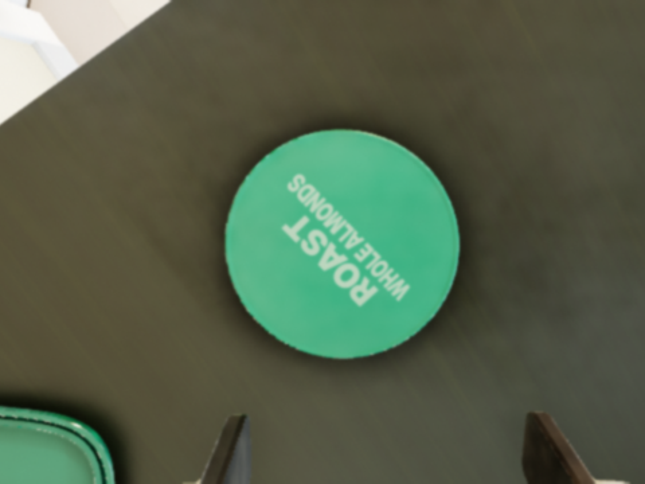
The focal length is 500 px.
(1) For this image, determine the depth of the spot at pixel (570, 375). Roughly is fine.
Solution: Estimated at 20 cm.
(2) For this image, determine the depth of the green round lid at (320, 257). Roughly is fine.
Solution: Estimated at 19 cm.
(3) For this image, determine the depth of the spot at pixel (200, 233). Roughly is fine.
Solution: Estimated at 20 cm.
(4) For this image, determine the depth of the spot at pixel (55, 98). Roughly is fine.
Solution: Estimated at 19 cm.
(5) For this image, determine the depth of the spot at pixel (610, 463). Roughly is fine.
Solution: Estimated at 20 cm.
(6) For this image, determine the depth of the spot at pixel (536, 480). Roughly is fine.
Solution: Estimated at 14 cm.
